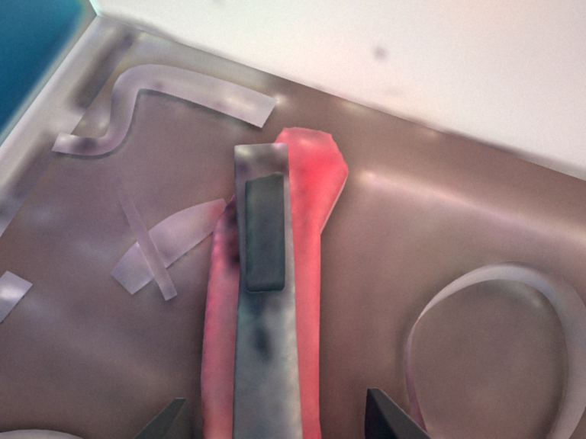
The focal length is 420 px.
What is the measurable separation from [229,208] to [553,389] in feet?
0.35

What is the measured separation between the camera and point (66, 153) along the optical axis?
145mm

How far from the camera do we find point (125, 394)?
11.9cm

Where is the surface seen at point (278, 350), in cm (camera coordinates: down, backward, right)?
(3.3, -10.6, -0.4)

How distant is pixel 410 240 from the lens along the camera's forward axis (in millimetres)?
136

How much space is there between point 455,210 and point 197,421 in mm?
103

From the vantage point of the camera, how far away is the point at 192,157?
14.5cm

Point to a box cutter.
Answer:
[283, 362]

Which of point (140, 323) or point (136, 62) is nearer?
point (140, 323)

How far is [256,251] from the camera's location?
0.360 ft

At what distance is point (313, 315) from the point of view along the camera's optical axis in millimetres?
114

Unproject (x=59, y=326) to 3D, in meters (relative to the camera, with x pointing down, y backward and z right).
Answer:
(0.032, -0.125, -0.070)

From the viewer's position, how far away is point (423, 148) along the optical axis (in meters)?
0.15

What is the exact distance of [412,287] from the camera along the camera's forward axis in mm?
131

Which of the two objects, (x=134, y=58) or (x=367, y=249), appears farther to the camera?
(x=134, y=58)

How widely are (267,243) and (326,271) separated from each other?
1.16 inches

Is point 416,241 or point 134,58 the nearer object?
point 416,241

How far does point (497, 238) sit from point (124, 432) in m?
0.13
